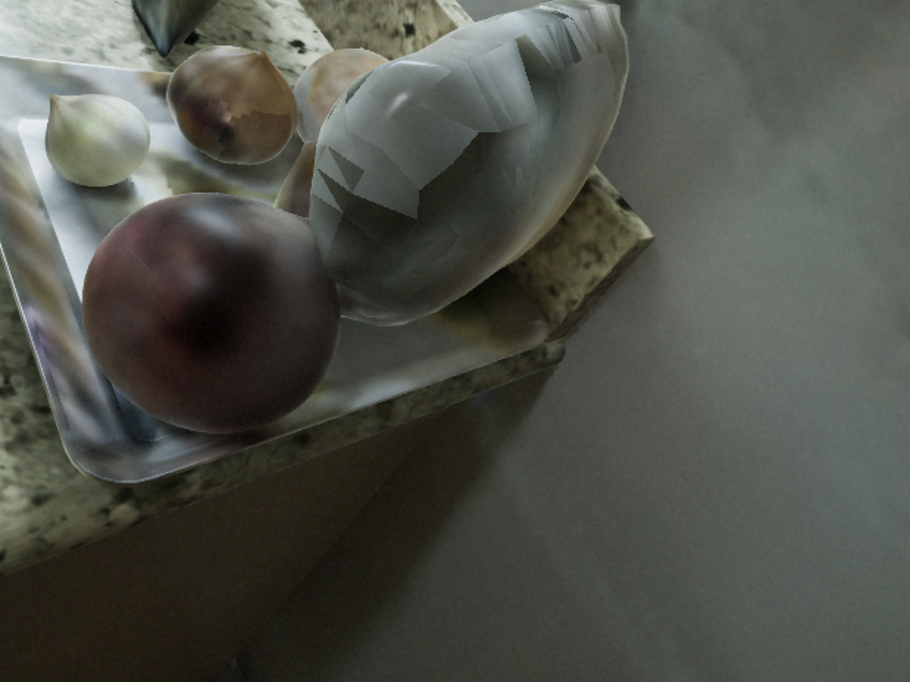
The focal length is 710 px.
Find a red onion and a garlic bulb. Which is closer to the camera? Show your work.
Red onion: at (172, 312), depth ≈ 24.7 cm
Garlic bulb: at (105, 143), depth ≈ 34.1 cm
Compare the depths: 24.7 < 34.1
Closer to the camera: red onion
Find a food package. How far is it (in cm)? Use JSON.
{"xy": [406, 196], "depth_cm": 24.8}
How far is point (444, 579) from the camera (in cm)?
63.3
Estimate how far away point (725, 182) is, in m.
0.392
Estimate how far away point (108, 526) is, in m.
0.285
